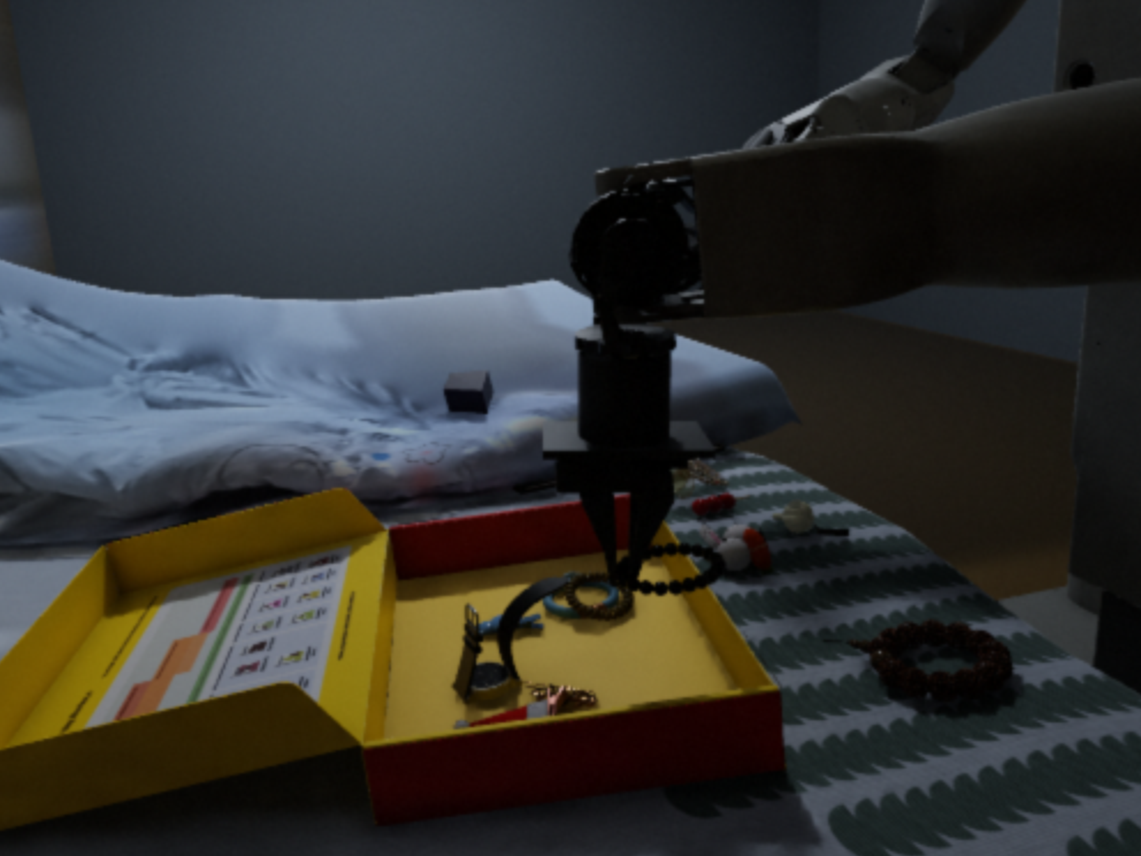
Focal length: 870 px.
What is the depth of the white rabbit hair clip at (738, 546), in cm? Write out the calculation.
Physical span ≈ 5.9 cm
Endpoints: (704, 542), (768, 551)
Span in the image = √((768 − 704)² + (551 − 542)²) = 65 px
Depth = focal length × physical span / span in the image = 870 × 5.9 / 65 = 79.0 cm
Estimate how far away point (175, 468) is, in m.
1.07
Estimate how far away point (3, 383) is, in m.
1.47
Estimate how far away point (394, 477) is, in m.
1.05
